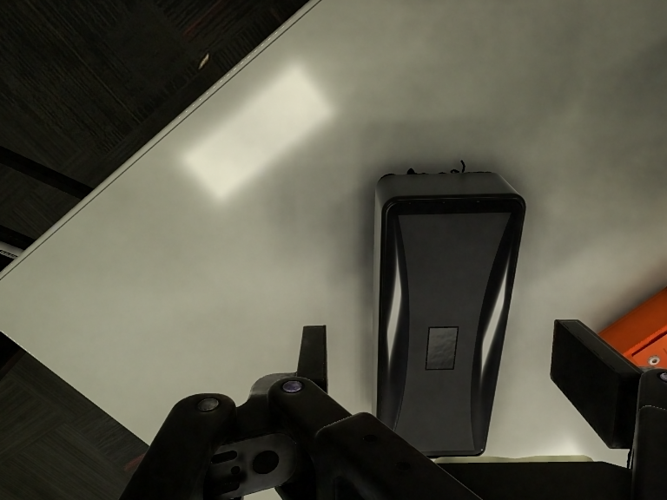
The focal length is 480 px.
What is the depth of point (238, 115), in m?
0.172
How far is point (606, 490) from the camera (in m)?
0.082
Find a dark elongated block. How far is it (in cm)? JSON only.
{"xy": [430, 231], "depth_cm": 16.1}
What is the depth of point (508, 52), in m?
0.162
